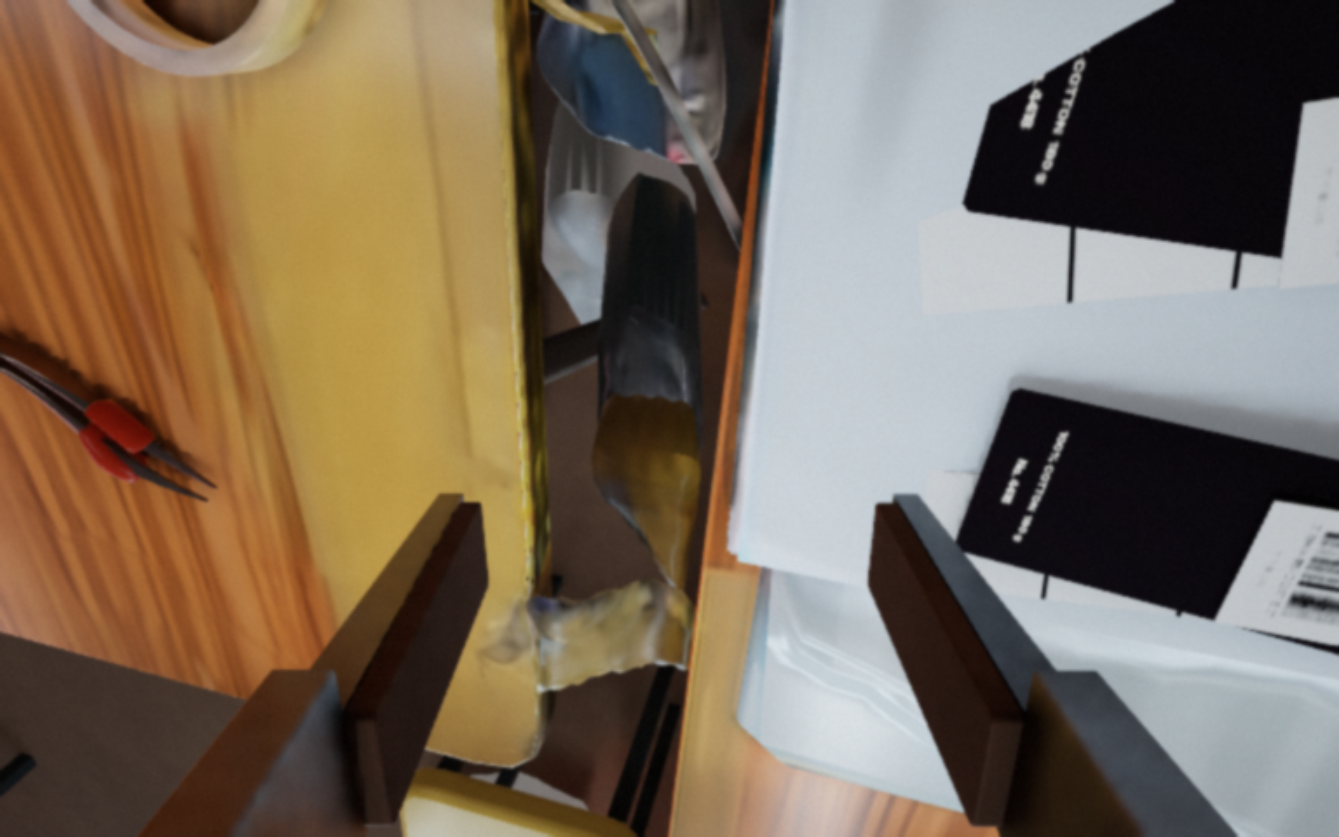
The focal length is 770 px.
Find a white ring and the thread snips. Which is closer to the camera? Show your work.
White ring: at (140, 32), depth ≈ 21.5 cm
Thread snips: at (95, 422), depth ≈ 29.6 cm
Compare the depths: 21.5 < 29.6
Closer to the camera: white ring
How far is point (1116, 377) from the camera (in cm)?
17.7
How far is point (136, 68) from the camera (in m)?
0.237
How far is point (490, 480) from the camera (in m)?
0.278
